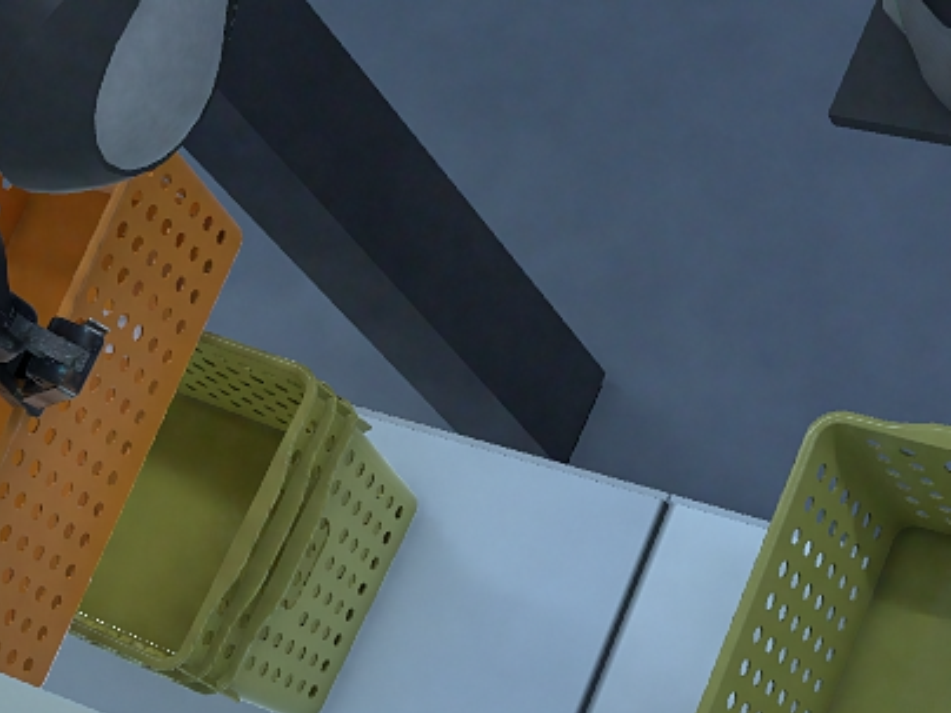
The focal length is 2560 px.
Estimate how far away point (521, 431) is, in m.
2.448
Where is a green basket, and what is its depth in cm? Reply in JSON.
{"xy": [351, 624], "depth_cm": 135.9}
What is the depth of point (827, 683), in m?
1.218
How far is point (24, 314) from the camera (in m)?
1.024
